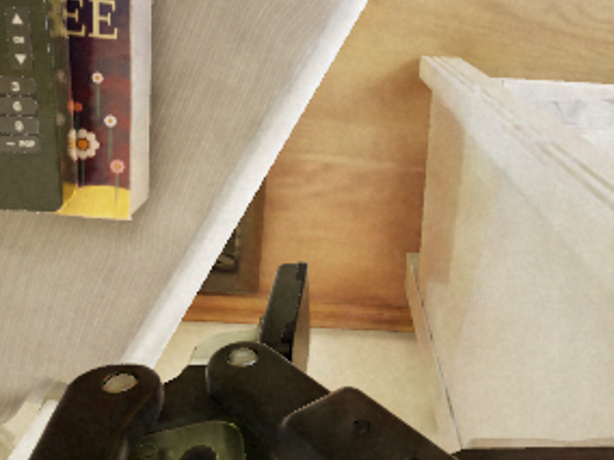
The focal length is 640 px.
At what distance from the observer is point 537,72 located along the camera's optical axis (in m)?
0.760

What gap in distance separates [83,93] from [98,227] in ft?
0.257

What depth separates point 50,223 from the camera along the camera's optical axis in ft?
1.081

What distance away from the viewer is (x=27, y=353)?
36.3 centimetres

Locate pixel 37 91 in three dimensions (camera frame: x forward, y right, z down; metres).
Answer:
(0.249, -0.099, -0.053)

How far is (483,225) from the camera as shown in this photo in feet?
1.484

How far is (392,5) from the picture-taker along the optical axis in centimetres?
73.8

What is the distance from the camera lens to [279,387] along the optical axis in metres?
0.103

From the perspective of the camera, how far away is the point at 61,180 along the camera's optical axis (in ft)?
0.866

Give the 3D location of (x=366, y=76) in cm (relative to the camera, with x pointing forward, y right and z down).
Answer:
(77.2, 7.5, -19.2)

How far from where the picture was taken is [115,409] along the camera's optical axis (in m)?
0.101

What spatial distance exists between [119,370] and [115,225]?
0.229m

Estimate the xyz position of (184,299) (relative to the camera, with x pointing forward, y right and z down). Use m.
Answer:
(0.375, -0.065, 0.035)

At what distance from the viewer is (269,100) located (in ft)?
1.000
